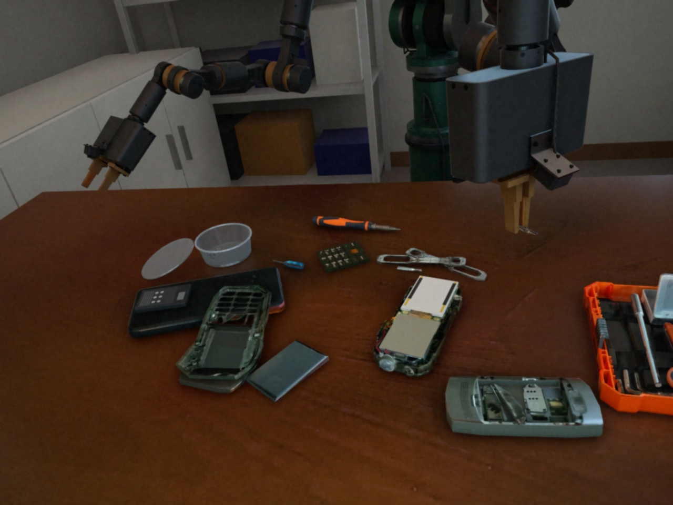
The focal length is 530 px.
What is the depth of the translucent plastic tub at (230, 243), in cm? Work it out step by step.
Actual size ≈ 6.2 cm
Edge pixels: (199, 250), (250, 240)
Size in pixels = √((250 - 199)² + (250 - 240)²) = 52 px
Depth = focal length · actual size / size in pixels = 530 · 6.2 / 52 = 63.2 cm
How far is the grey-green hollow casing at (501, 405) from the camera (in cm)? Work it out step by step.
Actual size ≈ 10.9 cm
Edge pixels: (445, 404), (600, 408)
Size in pixels = √((600 - 445)² + (408 - 404)²) = 155 px
Depth = focal length · actual size / size in pixels = 530 · 10.9 / 155 = 37.3 cm
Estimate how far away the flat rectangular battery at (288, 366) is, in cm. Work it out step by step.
Actual size ≈ 6.4 cm
Edge pixels: (259, 390), (313, 348)
Size in pixels = √((313 - 259)² + (390 - 348)²) = 68 px
Depth = focal length · actual size / size in pixels = 530 · 6.4 / 68 = 49.9 cm
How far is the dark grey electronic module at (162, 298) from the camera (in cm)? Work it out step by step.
Actual size ≈ 5.6 cm
Edge pixels: (137, 302), (189, 295)
Size in pixels = √((189 - 137)² + (302 - 295)²) = 52 px
Depth = focal length · actual size / size in pixels = 530 · 5.6 / 52 = 57.1 cm
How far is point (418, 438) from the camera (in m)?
0.396
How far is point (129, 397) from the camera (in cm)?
46.9
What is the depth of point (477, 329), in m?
0.492
